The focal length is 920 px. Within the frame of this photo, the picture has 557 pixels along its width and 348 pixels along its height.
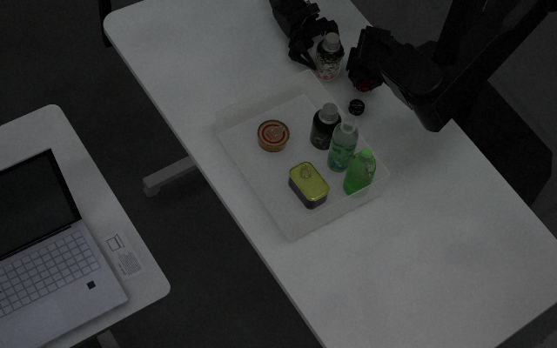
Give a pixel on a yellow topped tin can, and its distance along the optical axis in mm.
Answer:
(313,188), 2051 mm

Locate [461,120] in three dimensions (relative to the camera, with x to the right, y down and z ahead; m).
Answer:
(0.533, -0.156, 2.669)

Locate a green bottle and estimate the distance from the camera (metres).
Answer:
(366,166), 1.995 metres

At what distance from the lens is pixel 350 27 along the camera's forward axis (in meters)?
2.360

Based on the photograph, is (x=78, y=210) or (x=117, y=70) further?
(x=117, y=70)

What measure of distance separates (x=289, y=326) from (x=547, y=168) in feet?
3.047

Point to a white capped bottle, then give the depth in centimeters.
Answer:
(346, 137), 200.6 centimeters

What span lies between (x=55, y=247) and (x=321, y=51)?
2.524 feet

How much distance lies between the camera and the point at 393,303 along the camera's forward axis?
197.6 cm

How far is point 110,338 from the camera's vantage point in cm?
258.8

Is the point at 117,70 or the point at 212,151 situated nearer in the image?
the point at 212,151

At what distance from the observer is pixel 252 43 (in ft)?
7.569

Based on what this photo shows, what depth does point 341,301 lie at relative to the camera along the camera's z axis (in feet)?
6.456

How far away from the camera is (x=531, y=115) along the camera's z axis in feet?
10.550

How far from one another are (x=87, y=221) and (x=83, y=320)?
251 mm

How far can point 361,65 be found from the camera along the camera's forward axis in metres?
2.150

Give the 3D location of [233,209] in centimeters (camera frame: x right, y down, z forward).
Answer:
(-10.1, 7.9, 206.0)

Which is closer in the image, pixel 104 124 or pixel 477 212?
pixel 477 212

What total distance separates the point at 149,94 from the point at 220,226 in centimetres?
78.1

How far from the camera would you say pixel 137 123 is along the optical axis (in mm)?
3058
